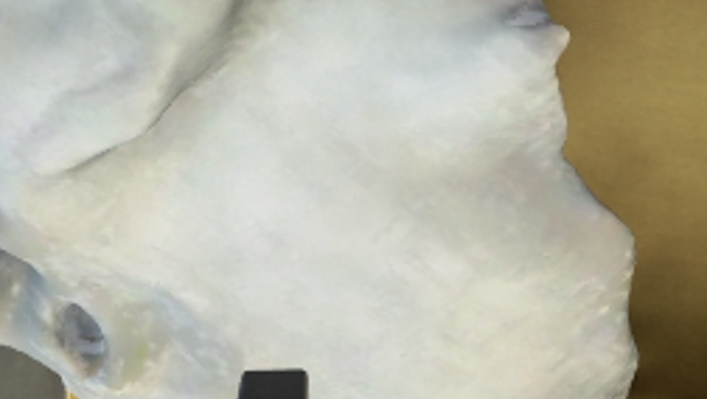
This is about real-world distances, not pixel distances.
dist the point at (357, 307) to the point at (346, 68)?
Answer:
About 5.0 centimetres.
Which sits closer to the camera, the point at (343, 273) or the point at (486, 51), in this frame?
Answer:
The point at (486, 51).
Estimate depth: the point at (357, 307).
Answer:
About 28.0 centimetres.
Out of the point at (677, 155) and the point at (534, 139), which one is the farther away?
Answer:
The point at (677, 155).
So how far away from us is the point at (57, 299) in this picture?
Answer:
About 31.4 centimetres.
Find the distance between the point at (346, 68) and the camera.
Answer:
About 25.3 centimetres.
